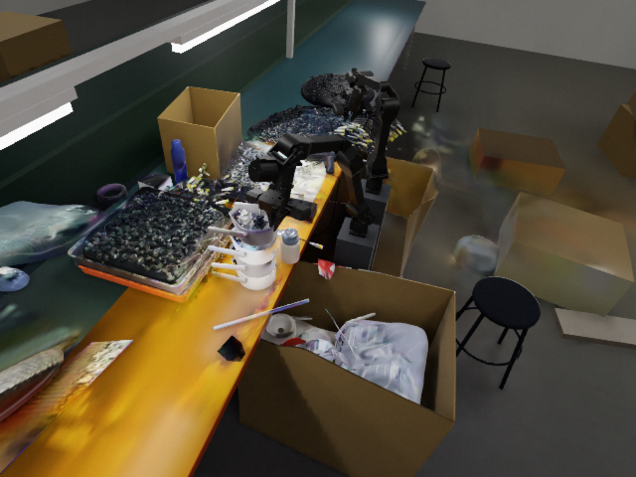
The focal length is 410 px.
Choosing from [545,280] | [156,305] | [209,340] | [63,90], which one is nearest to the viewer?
[63,90]

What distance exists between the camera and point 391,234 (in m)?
2.06

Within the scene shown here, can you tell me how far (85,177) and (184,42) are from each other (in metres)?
0.97

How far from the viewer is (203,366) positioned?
1099 millimetres

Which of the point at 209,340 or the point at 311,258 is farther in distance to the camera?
the point at 311,258

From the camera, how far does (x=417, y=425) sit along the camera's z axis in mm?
1173

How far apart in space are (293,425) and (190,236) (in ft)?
2.71

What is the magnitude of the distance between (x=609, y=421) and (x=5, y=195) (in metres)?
2.76

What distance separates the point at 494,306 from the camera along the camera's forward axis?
1765 millimetres

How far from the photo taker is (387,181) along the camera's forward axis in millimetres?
2562

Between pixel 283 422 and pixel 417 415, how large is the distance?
25.55 inches

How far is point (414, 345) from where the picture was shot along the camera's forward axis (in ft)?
4.75

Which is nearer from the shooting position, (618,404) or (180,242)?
(180,242)

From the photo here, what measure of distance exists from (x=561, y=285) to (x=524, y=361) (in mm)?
537

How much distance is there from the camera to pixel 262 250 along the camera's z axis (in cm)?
119.9

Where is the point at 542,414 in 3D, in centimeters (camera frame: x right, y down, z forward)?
(103.7, 81.7, 189.3)

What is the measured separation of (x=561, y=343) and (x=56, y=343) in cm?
232.4

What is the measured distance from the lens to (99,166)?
1.76 meters

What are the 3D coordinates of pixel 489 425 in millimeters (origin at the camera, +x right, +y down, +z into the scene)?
(769, 840, 1834)

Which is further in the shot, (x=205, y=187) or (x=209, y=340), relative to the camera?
(x=205, y=187)

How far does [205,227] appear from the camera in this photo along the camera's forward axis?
1393 millimetres

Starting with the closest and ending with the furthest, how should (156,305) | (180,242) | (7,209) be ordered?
(156,305), (180,242), (7,209)

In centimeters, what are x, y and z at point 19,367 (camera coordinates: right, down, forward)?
(-75.2, 32.4, 103.0)
